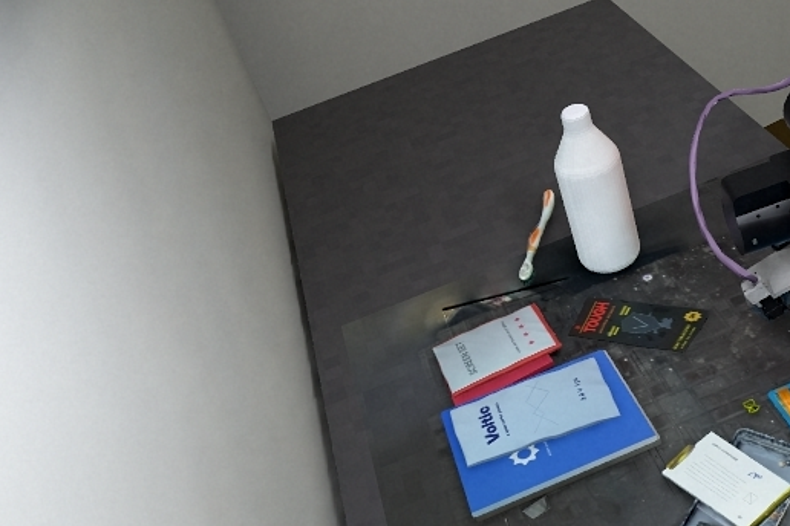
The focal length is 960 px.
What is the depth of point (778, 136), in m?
1.89
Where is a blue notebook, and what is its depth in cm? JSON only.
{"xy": [535, 464], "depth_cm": 94.9}
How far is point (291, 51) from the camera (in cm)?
191.9
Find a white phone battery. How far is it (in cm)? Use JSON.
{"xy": [721, 487], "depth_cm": 86.9}
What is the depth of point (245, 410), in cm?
83.0
